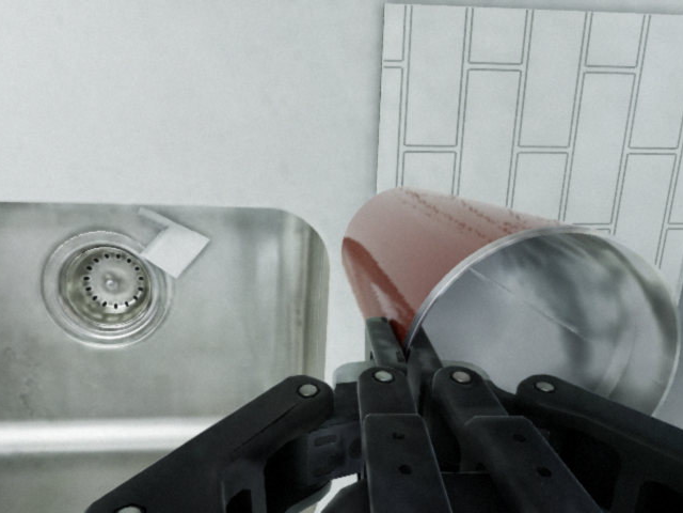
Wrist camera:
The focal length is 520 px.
Q1. Figure out whether point (666, 58) or the sink drain strainer @ (110, 291) is nearer the camera. Reply in plain English.
A1. Point (666, 58) is closest.

Q2. Depth check: which is nearer the camera, the small white block @ (180, 251) or point (308, 166)? Reply in plain English.
A2. Point (308, 166), I think.

Q3. I'd like the distance from the camera to point (621, 37). Reply in plain English.
A3. Depth: 32.5 cm.

Q4. Distance of point (499, 481) from the lens? Reply in plain English.
A4. Around 8.9 cm.

Q5. Please tell me the depth of point (17, 199) as seen from the camera. Reply in plain English.
A5. About 30.2 cm from the camera.

Q6. Could you tell me how far apart the small white block @ (180, 251) and the sink drain strainer @ (110, 291) really are? Reply in plain English.
A6. I'd say 10.0 cm.

Q7. Work out how far point (571, 143) is from the camera's viewpoint. Reply in plain English.
A7. Looks like 33.8 cm.

